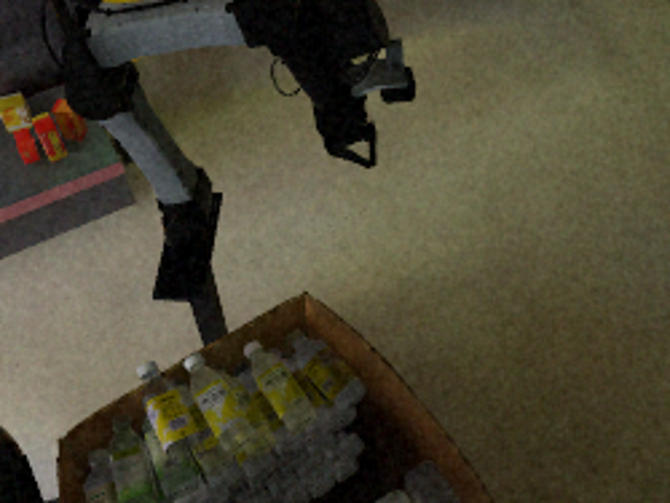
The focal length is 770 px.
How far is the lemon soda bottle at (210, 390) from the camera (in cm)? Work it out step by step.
Actual size ≈ 17.0 cm
Edge pixels: (191, 356), (244, 449)
Size in pixels = √((244 - 191)² + (449 - 356)²) = 107 px
Distance = focal length × actual size / size in pixels = 770 × 17.0 / 107 = 122.3 cm
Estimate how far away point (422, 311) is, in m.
1.82
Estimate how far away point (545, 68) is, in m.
2.28
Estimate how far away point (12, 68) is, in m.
1.97
